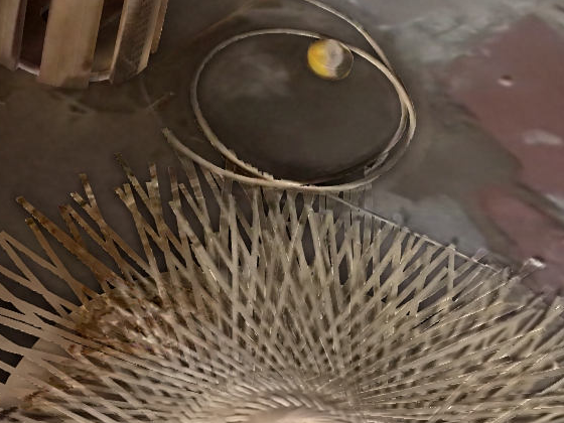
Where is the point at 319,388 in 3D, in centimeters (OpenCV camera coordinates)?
(3.1, 14.5, 109.0)

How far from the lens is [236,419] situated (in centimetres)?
103.7

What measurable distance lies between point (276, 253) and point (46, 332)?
23.4 cm

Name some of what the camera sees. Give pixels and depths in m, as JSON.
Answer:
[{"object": "pale hoop rings", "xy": [265, 180], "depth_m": 1.273}]

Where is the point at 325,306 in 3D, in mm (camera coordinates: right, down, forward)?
(39, 84, 1179)

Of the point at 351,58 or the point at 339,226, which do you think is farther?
the point at 351,58

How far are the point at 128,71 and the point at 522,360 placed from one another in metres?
0.479

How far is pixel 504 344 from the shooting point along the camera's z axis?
1.207 m

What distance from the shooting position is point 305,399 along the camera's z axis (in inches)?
42.13

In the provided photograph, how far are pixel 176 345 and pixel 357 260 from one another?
8.48 inches

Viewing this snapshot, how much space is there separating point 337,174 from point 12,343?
0.383 m

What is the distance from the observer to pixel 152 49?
4.508ft

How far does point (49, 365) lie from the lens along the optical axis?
106.4cm

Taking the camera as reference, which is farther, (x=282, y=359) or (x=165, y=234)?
(x=165, y=234)

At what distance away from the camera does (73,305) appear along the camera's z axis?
44.12 inches

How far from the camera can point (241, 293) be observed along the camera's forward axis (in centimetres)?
117.3

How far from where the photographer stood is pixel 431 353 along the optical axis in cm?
117.1

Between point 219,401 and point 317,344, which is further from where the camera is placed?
point 317,344
